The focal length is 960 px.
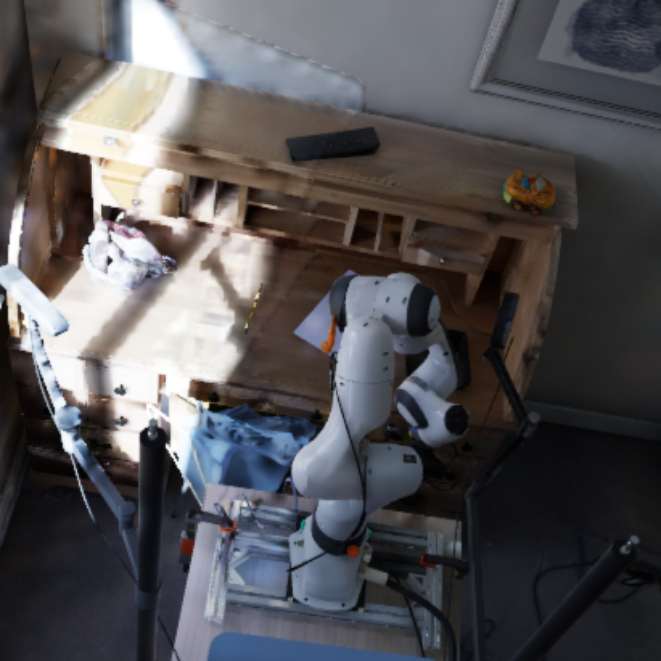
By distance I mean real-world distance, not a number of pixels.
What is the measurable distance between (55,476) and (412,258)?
4.124 ft

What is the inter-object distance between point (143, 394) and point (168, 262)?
13.34 inches

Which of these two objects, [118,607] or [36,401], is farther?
[118,607]

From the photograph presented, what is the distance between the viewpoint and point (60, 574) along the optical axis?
2.800 m

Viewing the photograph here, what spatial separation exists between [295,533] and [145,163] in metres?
0.909

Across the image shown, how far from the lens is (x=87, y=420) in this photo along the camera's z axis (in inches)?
102.91

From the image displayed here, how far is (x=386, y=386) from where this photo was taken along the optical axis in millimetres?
1793

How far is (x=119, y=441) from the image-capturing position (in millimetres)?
2658

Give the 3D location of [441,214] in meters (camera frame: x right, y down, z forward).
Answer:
(0.264, -0.275, 2.300)

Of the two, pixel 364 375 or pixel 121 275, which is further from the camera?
pixel 121 275

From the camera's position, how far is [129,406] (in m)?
2.524

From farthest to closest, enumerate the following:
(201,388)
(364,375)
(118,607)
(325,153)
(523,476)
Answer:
1. (523,476)
2. (118,607)
3. (201,388)
4. (325,153)
5. (364,375)

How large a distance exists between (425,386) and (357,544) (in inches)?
15.35

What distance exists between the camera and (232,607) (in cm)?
204.6

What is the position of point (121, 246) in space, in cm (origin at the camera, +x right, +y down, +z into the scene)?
(-51.6, -20.6, 244.5)

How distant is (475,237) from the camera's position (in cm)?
244.1

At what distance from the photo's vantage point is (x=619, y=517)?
3.193 m
